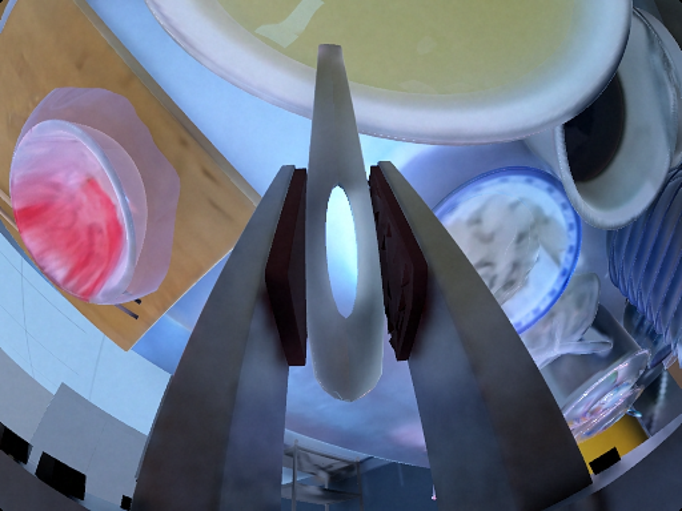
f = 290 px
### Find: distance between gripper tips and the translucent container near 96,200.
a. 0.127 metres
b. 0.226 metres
b

